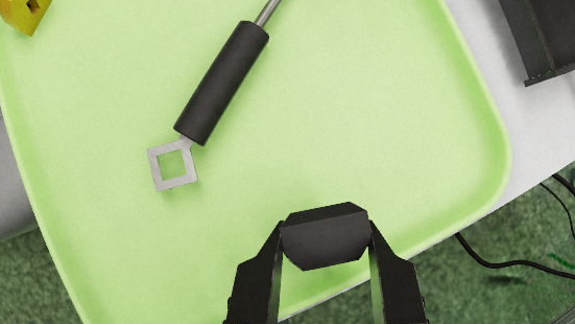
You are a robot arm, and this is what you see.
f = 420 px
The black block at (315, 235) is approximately 3 centimeters in width.
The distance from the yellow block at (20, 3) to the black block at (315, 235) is 21 centimeters.
